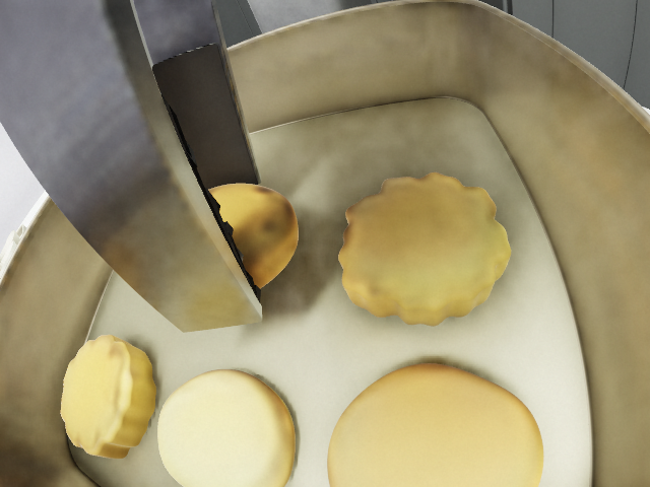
### If you stretched a string from point (340, 32) straight to point (368, 214), how long would it be?
3.5in

### What's the distance to the yellow scalloped cookie seen at (460, 251) from the camera position?
2.4in

### Please tell me the depth of the scalloped round cookie seen at (98, 397) as seen from the camera.
2.6in

### checking depth order, point (368, 214) or the pale yellow oval cookie seen at (242, 443) nearer the camera?
the pale yellow oval cookie seen at (242, 443)

### Measured from the camera, is point (312, 164) farther than point (378, 335)?
yep

### How far away does point (524, 101) sit from the point where this was shot?
2.7in

